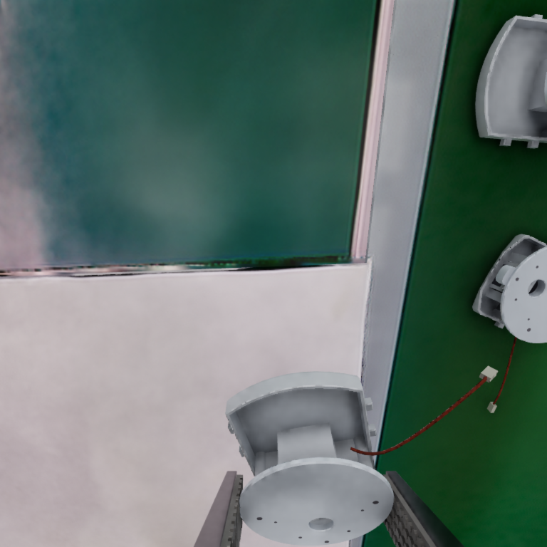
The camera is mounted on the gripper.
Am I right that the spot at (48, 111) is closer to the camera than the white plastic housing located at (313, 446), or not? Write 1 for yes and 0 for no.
0
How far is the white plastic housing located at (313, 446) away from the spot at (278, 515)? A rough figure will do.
0.03 metres.
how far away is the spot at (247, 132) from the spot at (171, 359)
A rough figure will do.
0.15 metres.
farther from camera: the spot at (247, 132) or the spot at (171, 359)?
The spot at (171, 359).
